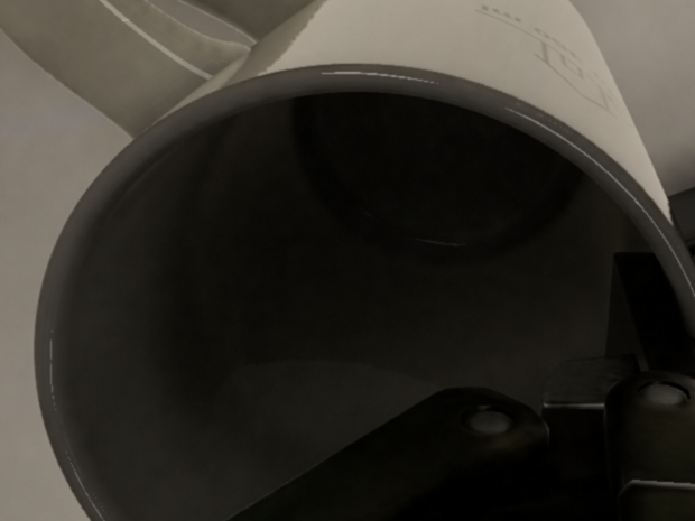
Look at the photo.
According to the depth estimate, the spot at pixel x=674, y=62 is 311 mm from the camera.
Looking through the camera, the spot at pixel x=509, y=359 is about 223 mm away.
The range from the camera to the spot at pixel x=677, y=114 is 316 mm.
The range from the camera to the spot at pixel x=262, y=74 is 135 mm.
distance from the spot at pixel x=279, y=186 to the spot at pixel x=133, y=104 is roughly 83 mm
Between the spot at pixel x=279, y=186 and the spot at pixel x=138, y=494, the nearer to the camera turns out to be the spot at pixel x=138, y=494.
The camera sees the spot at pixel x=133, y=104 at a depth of 165 mm.
